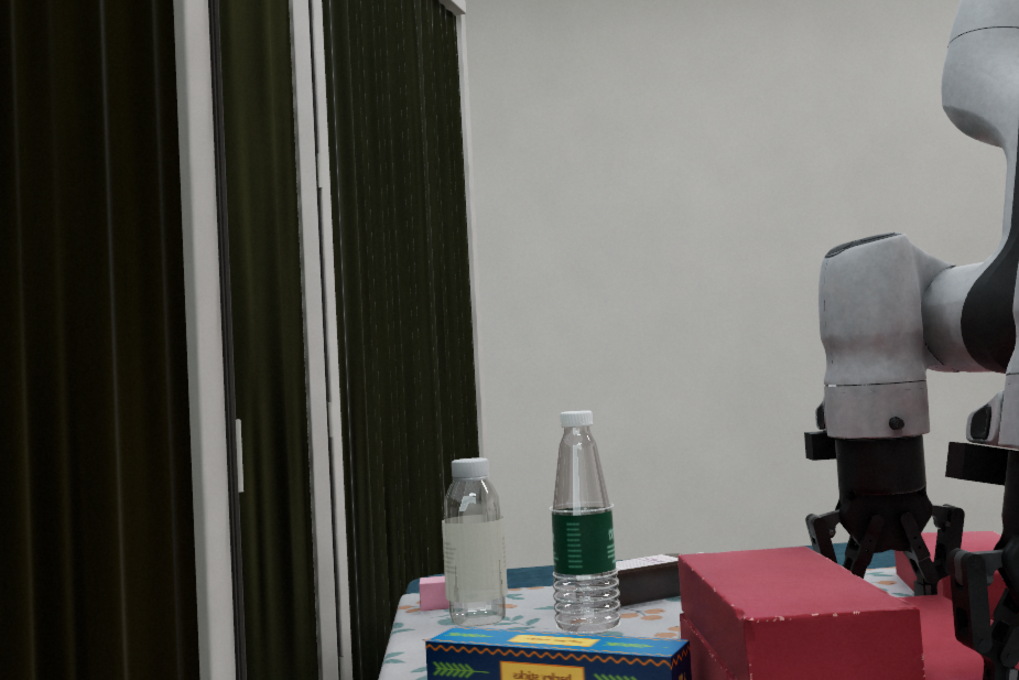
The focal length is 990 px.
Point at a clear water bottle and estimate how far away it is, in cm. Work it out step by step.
Position in the image: (586, 513)
Edges: (552, 524), (612, 521)
Size in the image = sqrt((612 - 552)**2 + (524 - 521)**2) = 60 px
True size ~ 6.1 cm
Depth = focal length * true size / size in the image = 990 * 6.1 / 60 = 100.7 cm
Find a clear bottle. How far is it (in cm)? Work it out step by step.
Position in the image: (472, 514)
Edges: (443, 544), (504, 540)
Size in the image = sqrt((504 - 443)**2 + (544 - 540)**2) = 61 px
True size ~ 6.5 cm
Depth = focal length * true size / size in the image = 990 * 6.5 / 61 = 105.5 cm
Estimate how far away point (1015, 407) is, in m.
0.620
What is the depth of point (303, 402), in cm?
124.6
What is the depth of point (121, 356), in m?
0.545
